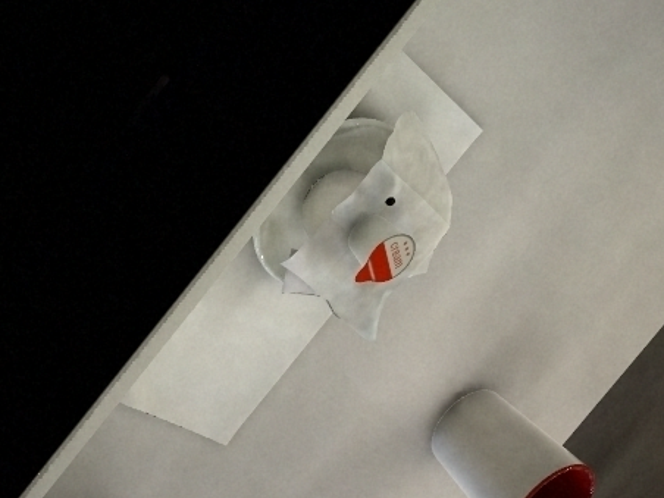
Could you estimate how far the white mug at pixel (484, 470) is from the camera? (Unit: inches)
roughly 37 in
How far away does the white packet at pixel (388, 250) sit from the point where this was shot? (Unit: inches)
roughly 28 in
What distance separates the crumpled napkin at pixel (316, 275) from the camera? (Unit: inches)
roughly 28 in
